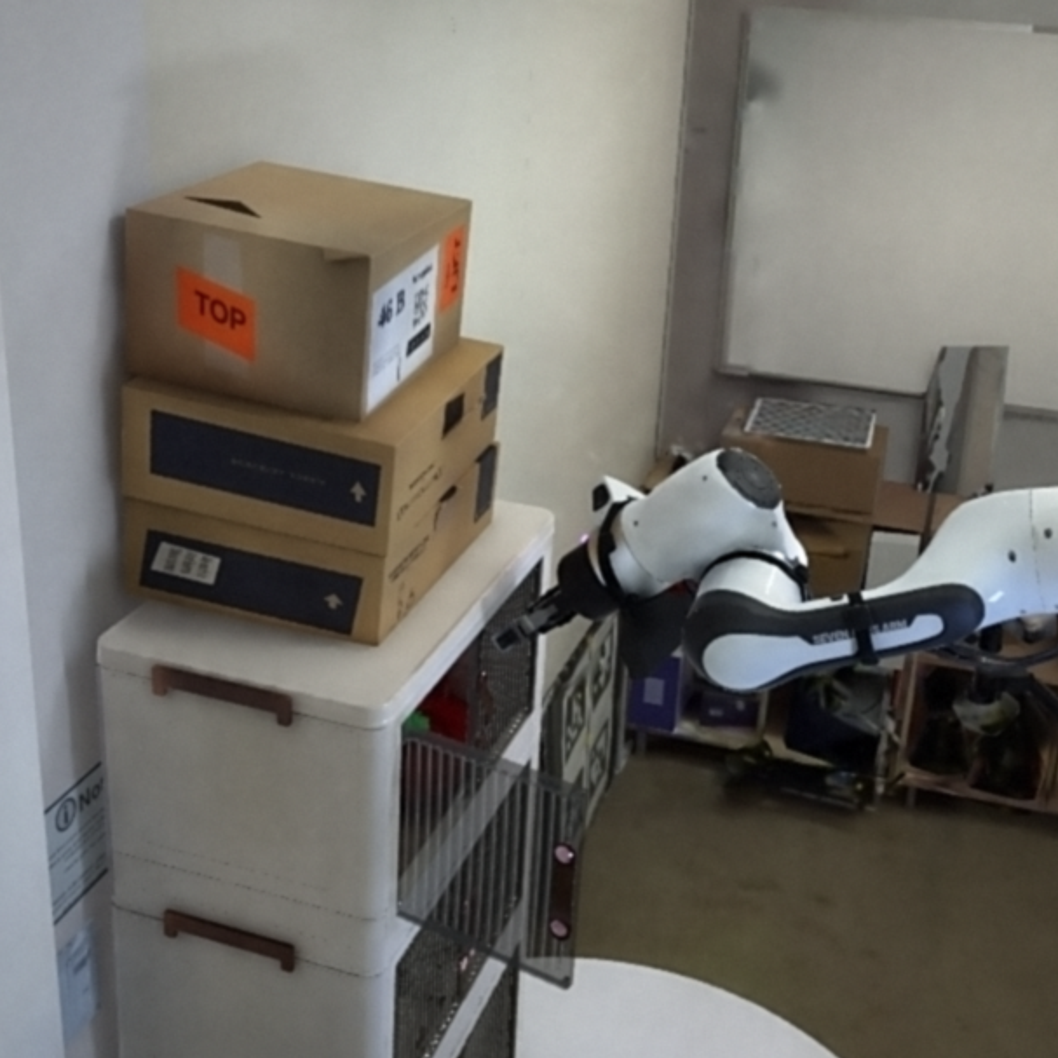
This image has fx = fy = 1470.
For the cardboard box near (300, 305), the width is 0.34 metres.
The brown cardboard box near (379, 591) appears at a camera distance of 1.34 metres.
